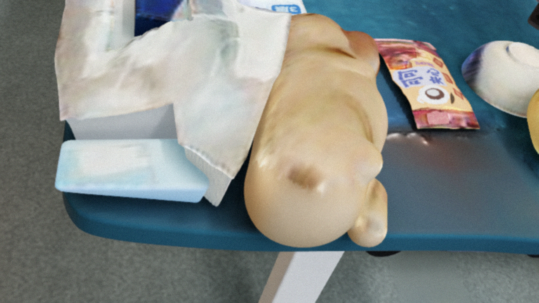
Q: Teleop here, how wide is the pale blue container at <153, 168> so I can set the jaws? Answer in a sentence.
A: It's about 44mm across.
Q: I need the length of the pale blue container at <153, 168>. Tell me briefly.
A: Around 104mm, longest side.
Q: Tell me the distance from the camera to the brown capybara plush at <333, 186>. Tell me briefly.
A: Estimated at 366mm.
